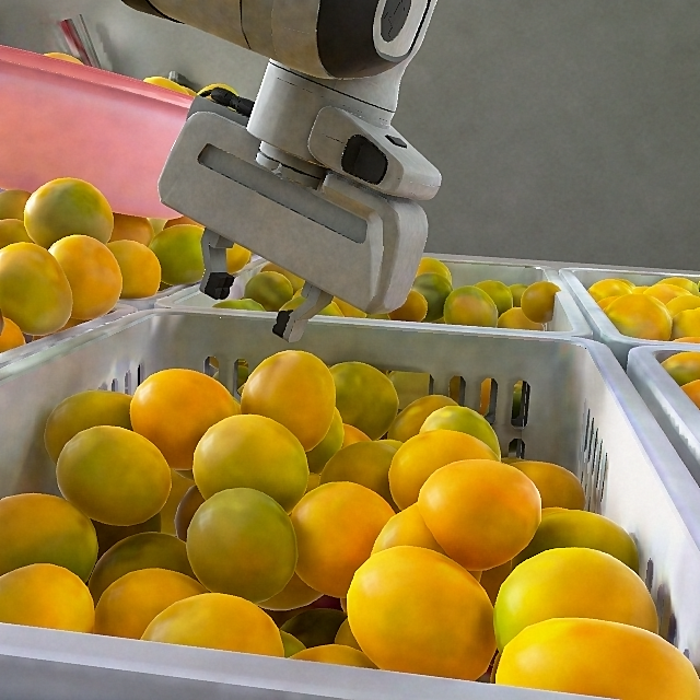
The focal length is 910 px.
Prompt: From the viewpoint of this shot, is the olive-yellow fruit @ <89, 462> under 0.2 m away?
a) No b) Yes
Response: a) No

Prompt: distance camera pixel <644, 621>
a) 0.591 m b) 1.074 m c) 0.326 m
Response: c) 0.326 m

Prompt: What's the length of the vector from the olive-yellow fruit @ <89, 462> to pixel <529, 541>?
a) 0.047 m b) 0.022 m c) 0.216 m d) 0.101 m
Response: c) 0.216 m

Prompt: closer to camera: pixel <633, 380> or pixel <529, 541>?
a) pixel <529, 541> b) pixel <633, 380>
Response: a) pixel <529, 541>

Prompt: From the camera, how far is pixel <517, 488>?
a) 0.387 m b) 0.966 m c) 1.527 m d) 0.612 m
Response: a) 0.387 m

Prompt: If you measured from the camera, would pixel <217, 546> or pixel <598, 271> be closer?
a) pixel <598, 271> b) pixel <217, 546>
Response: b) pixel <217, 546>

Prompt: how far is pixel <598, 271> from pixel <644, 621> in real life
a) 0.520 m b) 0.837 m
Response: b) 0.837 m

